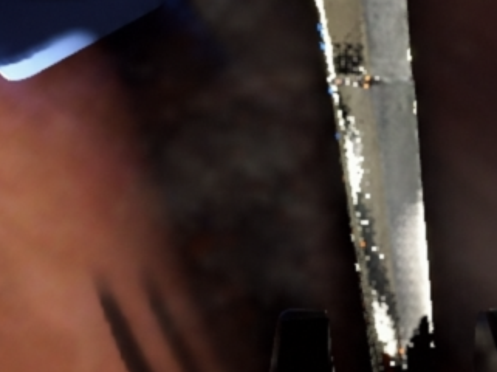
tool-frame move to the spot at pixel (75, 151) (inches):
1.9 left, 0.9 up, 0.7 forward
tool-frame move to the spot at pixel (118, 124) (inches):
1.7 left, 1.1 up, 0.8 forward
